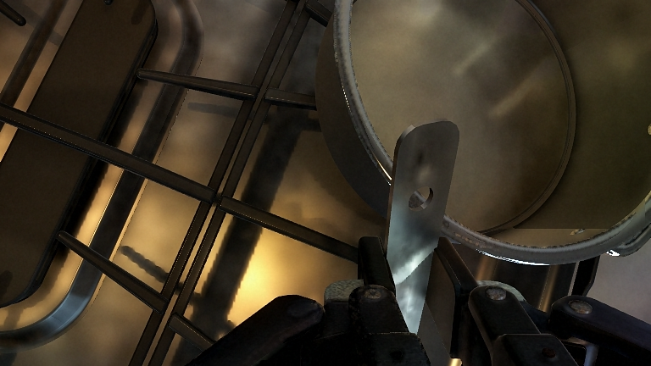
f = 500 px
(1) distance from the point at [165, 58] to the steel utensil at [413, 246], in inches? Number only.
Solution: 11.1
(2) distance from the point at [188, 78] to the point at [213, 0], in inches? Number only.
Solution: 4.7
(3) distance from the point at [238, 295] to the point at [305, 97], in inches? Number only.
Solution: 6.2
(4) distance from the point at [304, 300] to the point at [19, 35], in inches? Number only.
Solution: 13.7
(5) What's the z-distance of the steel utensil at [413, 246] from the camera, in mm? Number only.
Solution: 151
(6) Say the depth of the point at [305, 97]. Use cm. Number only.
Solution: 32.8
